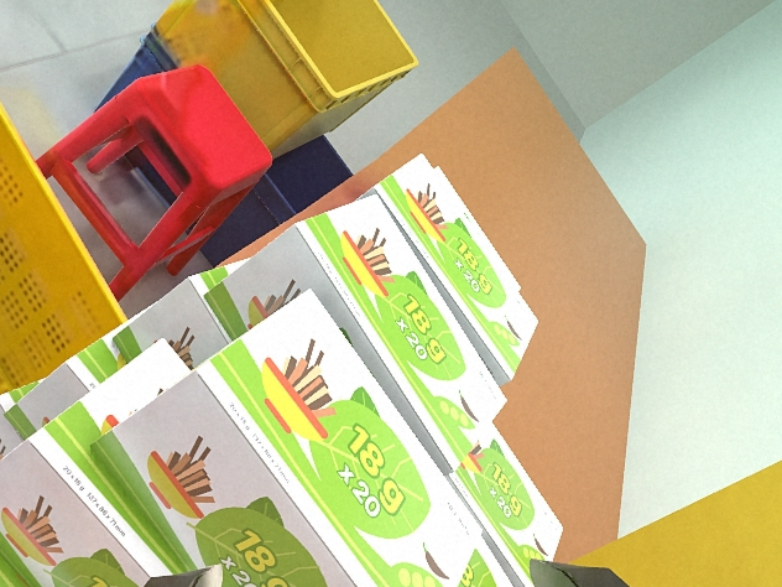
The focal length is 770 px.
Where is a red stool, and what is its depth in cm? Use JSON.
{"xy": [162, 112], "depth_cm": 142.4}
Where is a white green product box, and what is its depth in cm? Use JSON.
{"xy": [370, 526], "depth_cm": 30.3}
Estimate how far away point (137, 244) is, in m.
1.867
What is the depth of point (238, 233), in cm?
195.8
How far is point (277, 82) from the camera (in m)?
1.634
